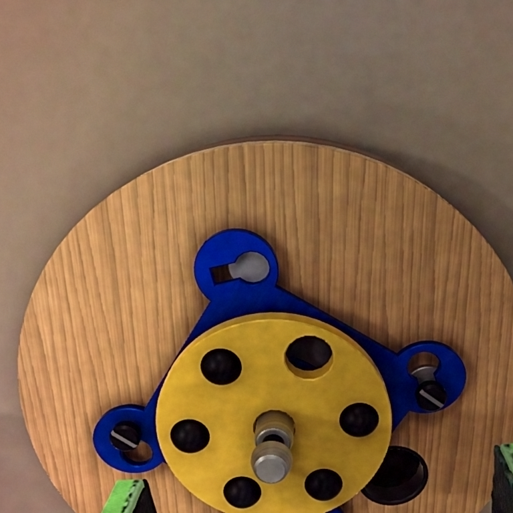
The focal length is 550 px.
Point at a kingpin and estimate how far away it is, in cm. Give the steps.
Pixel: (276, 435)
Edge pixels: (255, 446), (291, 447)
Span in the image = √((291 − 255)² + (447 − 446)²) = 36 px
Actual span ≈ 1.1 cm
Depth = focal length × actual span ÷ span in the image = 550 × 1.1 ÷ 36 = 16.8 cm
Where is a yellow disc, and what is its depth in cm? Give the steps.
Pixel: (210, 445)
Edge pixels: (156, 412), (391, 412)
Span in the image = 391 − 156 = 235 px
Actual span ≈ 7.4 cm
Depth = focal length × actual span ÷ span in the image = 550 × 7.4 ÷ 235 = 17.3 cm
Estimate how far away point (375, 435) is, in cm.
17.7
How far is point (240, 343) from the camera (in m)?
0.17
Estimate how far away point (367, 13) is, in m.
0.18
